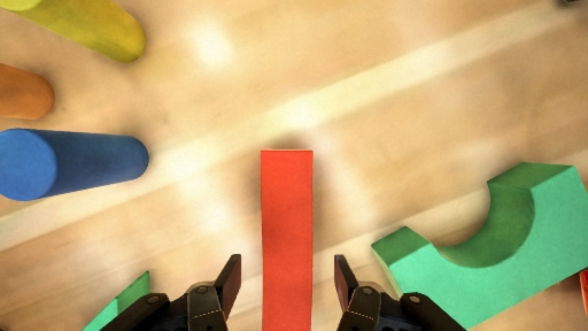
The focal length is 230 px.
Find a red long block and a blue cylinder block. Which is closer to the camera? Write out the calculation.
Red long block: pixel (293, 232), depth ≈ 16.1 cm
Blue cylinder block: pixel (28, 166), depth ≈ 11.6 cm
Compare the depths: 11.6 < 16.1
Closer: blue cylinder block
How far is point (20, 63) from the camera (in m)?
0.185
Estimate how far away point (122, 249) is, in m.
0.199
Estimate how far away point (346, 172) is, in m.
0.196
